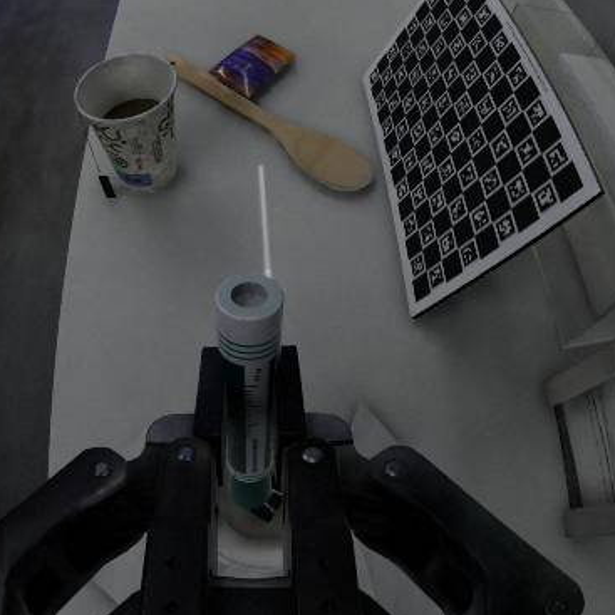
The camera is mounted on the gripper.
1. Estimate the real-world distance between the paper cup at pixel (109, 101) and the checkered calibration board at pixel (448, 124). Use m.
Roughly 0.308 m in a straight line.
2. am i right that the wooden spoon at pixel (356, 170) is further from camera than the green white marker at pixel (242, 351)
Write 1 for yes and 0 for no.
1
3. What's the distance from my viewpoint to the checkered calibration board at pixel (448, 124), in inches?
I'd estimate 15.7 in.
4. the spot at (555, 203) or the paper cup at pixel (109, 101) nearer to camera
The spot at (555, 203), it seems.
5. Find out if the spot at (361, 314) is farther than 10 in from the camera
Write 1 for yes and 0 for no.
1
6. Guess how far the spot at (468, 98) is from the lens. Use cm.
37.6 cm, roughly.
